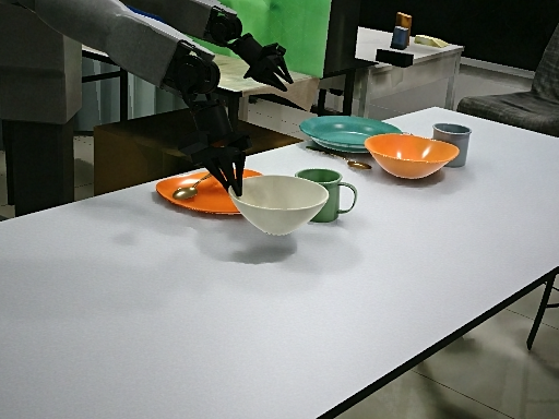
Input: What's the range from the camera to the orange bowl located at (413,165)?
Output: Around 180 centimetres
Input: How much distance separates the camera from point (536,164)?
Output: Around 203 centimetres
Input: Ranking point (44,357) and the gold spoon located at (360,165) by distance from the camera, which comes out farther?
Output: The gold spoon located at (360,165)
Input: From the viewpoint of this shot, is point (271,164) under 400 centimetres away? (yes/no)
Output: Yes
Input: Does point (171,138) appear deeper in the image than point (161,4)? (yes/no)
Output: Yes
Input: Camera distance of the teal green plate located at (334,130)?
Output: Around 215 centimetres
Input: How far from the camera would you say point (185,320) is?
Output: Around 121 centimetres
